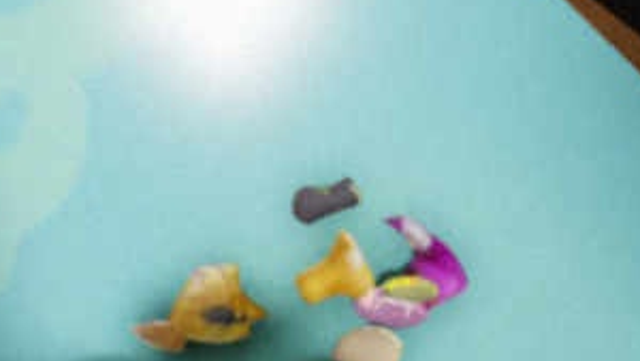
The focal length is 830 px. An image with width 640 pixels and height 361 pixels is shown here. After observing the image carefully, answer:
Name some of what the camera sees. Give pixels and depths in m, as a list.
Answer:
- magenta bloom (451, 272): 0.220 m
- purple rounded chunk (404, 302): 0.219 m
- orange flared scrap (314, 287): 0.217 m
- small dark oblong scrap (310, 197): 0.217 m

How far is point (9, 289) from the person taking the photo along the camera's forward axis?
0.219 metres

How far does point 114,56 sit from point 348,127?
64 mm

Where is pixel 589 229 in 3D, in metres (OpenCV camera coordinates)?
(0.072, 0.013, 0.232)

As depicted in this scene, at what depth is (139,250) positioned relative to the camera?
22.1 centimetres

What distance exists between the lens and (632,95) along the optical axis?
0.228 metres

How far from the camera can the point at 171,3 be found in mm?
213

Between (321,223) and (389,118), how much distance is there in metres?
0.033

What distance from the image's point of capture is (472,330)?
0.233 metres

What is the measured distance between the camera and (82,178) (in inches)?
8.53

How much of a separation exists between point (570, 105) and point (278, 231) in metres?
0.084

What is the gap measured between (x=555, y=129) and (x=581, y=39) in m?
0.024

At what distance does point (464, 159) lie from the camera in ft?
0.741

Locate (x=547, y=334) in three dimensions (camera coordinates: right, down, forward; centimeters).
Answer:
(6.2, 4.2, 23.5)

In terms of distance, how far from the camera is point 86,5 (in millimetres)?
211
